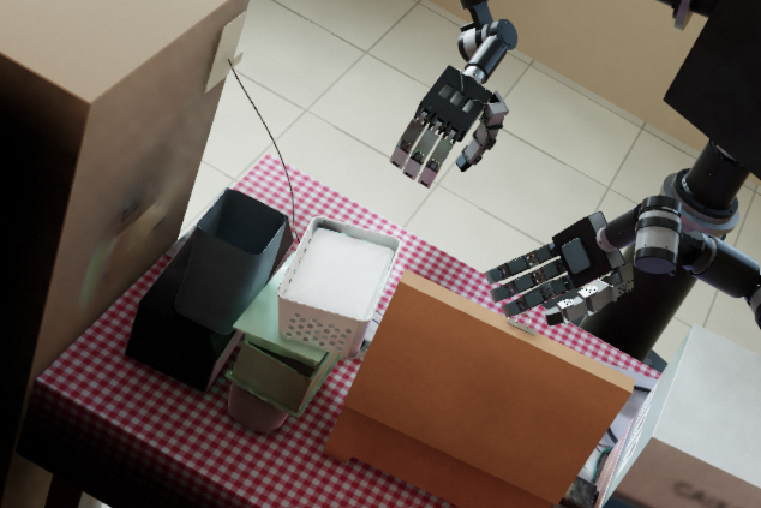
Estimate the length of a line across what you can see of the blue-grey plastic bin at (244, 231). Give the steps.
Actual size ≈ 20.4 cm
Edge pixels: (196, 322), (258, 200)
Apparent size = √((258 - 196)² + (322 - 200)²) = 137 px
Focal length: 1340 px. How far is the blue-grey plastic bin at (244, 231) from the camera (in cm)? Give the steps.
Distance from the camera = focal length × actual size / apparent size = 1340 × 20.4 / 137 = 199.5 cm
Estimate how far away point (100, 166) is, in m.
1.78
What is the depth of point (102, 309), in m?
2.12
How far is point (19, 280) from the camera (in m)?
1.86
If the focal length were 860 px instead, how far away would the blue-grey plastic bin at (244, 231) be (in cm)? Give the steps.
Distance from the camera = focal length × actual size / apparent size = 860 × 20.4 / 137 = 128.1 cm
